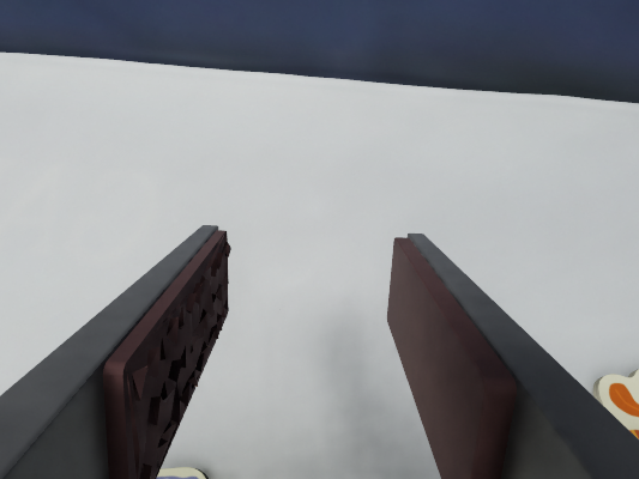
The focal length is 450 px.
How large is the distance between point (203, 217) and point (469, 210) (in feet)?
0.350

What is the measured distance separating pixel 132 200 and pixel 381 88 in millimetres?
125

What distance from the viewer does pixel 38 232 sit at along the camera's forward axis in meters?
0.182

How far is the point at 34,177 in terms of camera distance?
7.73 inches

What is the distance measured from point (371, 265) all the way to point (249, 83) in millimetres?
113

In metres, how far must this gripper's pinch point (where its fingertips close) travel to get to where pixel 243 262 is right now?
0.079

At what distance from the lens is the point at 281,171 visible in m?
0.194

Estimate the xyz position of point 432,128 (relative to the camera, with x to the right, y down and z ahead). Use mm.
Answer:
(50, -49, 203)

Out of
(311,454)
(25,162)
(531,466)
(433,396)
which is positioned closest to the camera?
(531,466)

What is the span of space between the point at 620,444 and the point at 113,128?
0.221 meters

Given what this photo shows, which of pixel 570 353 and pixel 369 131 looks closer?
pixel 570 353

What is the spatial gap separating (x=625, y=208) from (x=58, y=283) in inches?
8.69

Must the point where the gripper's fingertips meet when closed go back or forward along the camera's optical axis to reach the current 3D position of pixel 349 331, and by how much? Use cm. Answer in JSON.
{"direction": "forward", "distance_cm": 6.0}

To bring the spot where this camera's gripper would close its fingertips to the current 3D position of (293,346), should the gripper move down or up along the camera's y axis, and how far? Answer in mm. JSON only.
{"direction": "down", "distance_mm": 29}

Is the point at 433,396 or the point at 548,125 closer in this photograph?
the point at 433,396

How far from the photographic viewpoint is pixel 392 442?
0.141 meters

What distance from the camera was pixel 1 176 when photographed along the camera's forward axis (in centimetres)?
19.7

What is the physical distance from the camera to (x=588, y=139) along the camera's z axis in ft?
0.649

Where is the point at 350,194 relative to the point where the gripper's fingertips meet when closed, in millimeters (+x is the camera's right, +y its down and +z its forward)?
(15, -26, 89)

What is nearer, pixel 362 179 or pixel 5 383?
pixel 5 383

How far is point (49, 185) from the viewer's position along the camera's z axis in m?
0.194

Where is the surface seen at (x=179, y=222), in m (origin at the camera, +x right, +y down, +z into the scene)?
(-0.057, -0.007, 0.183)

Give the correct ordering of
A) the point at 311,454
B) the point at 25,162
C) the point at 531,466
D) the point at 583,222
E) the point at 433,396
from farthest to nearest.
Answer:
1. the point at 25,162
2. the point at 583,222
3. the point at 311,454
4. the point at 433,396
5. the point at 531,466

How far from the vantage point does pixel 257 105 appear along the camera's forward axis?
0.214 meters

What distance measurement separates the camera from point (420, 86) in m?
0.217

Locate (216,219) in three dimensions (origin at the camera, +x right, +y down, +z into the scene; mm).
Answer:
(-42, -8, 183)

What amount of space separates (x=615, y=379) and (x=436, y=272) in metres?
0.110
